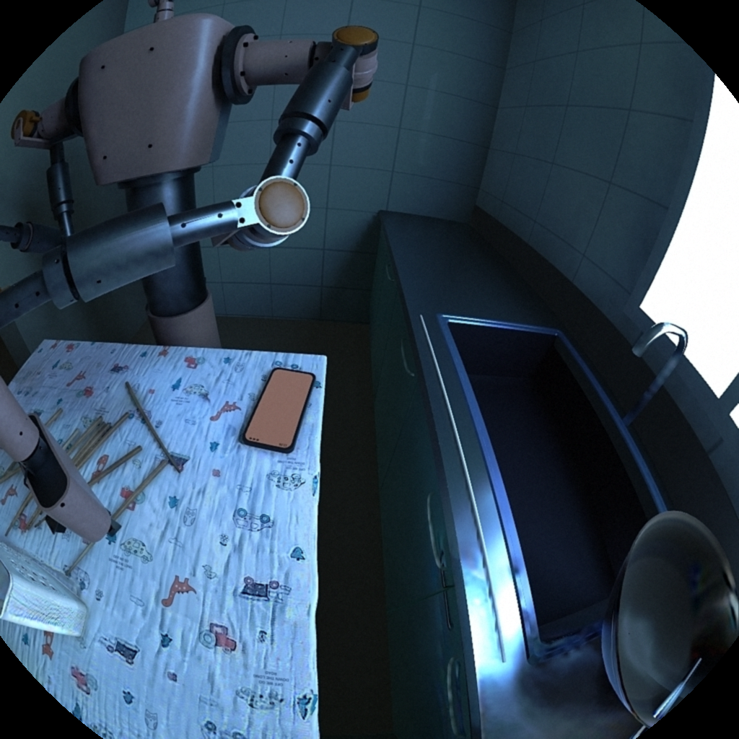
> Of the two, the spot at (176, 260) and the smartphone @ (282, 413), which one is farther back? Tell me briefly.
Probably the spot at (176, 260).
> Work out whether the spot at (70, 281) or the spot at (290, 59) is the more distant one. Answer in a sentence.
The spot at (290, 59) sits farther back.
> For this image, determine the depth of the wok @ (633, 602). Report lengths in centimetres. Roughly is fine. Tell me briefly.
Depth: 26 cm.
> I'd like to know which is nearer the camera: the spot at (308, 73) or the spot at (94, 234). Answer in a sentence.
It's the spot at (94, 234).
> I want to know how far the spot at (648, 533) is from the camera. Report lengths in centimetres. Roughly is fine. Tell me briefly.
27 cm or so.
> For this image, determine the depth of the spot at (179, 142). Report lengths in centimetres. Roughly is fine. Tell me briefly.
Close to 36 cm.
